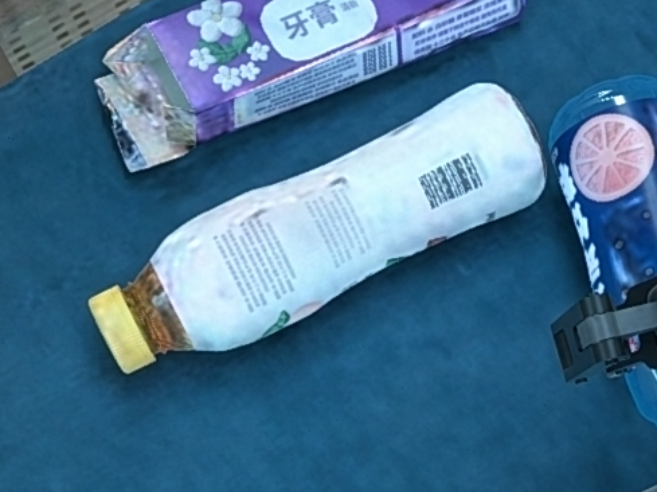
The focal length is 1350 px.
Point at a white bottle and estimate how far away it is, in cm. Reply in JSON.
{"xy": [476, 157], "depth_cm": 62.8}
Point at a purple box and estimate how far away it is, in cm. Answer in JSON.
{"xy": [286, 51], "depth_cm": 67.9}
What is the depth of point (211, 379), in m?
0.654
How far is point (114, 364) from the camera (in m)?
0.657
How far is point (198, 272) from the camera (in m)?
0.606
